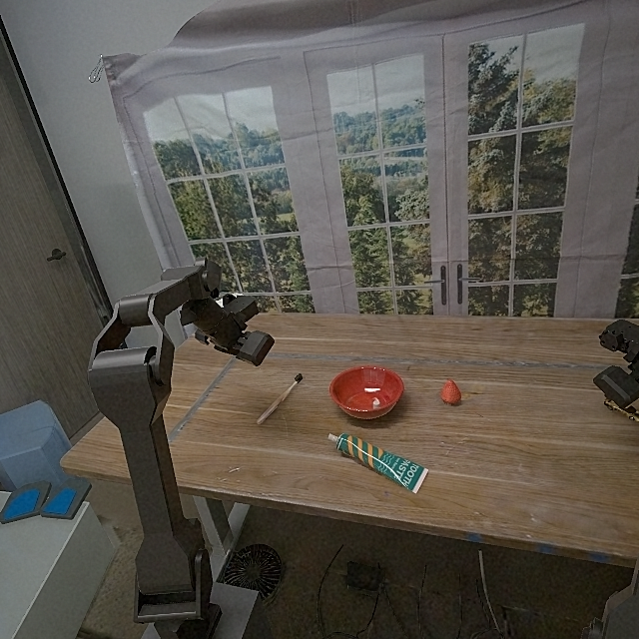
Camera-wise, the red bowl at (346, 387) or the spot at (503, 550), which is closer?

The red bowl at (346, 387).

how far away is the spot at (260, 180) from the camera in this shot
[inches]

About 48.0 inches.

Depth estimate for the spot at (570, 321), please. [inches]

About 45.9 inches.

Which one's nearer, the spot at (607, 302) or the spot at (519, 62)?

The spot at (519, 62).

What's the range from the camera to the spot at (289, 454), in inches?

About 33.2 inches.

